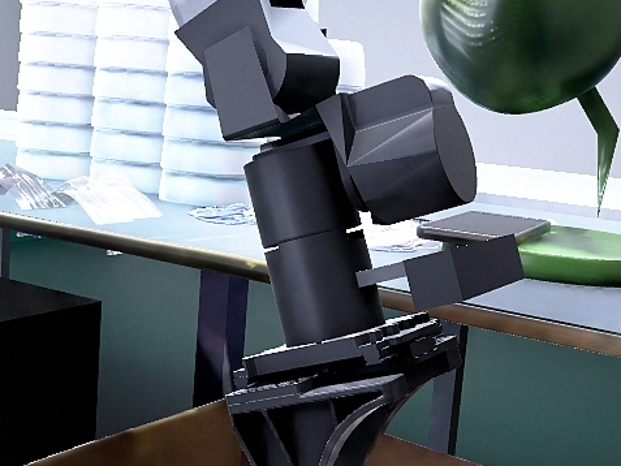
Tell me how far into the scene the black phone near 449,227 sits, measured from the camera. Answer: ~0.814 metres
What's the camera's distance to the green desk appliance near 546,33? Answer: ~0.783 metres
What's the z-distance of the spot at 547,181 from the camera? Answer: ~1.811 metres
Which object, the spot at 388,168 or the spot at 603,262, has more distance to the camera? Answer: the spot at 603,262
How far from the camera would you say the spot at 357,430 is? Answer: ~0.559 metres
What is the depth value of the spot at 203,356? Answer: ~0.834 metres
